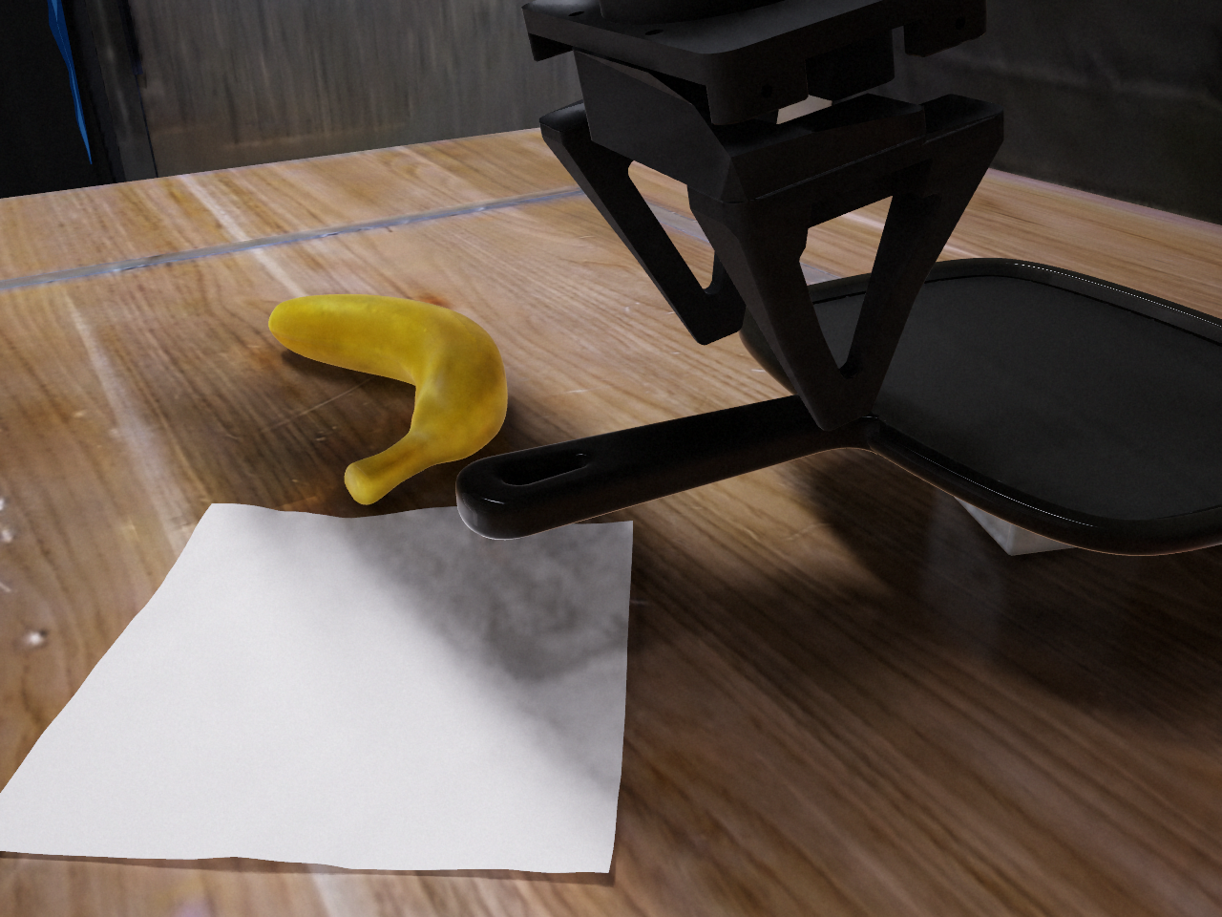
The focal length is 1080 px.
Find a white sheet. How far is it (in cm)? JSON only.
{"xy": [502, 755], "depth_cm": 27.0}
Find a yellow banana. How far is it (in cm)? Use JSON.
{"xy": [454, 412], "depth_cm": 39.2}
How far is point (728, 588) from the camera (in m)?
0.334
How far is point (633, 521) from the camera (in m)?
0.370
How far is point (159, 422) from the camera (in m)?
0.445
